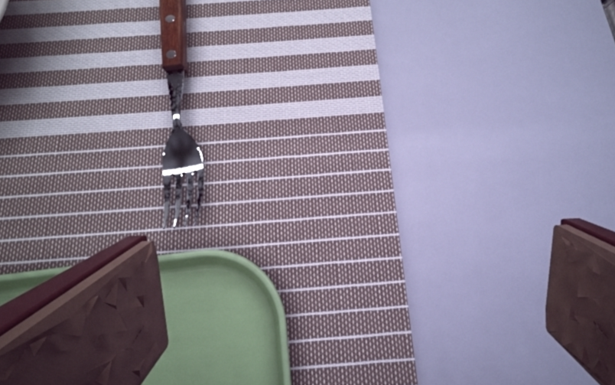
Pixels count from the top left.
> Which lies at the greater depth: the spot at pixel <564, 233> or the spot at pixel <205, 243>?
The spot at pixel <205, 243>.
> In terms of distance from the camera, by what margin does the spot at pixel <76, 120> exceed the spot at pixel <380, 236>?
36 millimeters.
> What's the depth of the spot at pixel <379, 244> in this frame?
203 millimeters.
> Depth reading at the spot at pixel <202, 296>?
200 millimeters.
> For this image, determine the depth of the spot at pixel <97, 236>.
218 millimeters.
> Measure the spot at pixel <202, 296> to the spot at pixel <97, 236>, straight line.
72 millimeters.
